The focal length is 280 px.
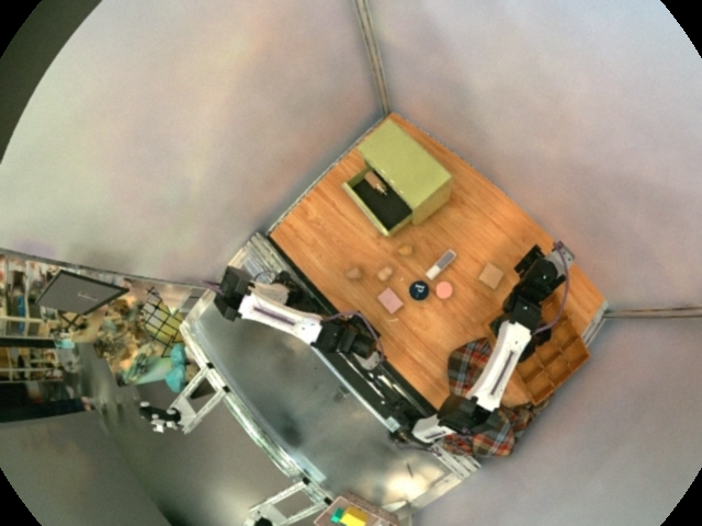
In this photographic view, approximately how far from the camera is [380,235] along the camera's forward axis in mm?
952

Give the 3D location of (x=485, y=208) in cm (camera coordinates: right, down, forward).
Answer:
(46.4, -18.8, 87.9)

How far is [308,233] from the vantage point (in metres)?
1.01

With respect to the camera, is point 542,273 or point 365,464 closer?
point 542,273

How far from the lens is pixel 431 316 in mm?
869

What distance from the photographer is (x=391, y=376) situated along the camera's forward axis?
87.9cm

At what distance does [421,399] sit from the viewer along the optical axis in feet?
2.76

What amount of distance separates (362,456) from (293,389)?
13.91 inches

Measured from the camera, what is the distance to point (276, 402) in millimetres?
936

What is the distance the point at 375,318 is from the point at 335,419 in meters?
0.39

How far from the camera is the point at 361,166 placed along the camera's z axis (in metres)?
1.01

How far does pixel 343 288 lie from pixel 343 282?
23 mm

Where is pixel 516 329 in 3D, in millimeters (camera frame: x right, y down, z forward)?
(326, 131, 476)

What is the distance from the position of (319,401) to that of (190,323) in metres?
0.67

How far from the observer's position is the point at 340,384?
897 millimetres

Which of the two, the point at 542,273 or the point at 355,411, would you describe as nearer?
the point at 542,273

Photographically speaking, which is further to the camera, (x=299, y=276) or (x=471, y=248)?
(x=299, y=276)
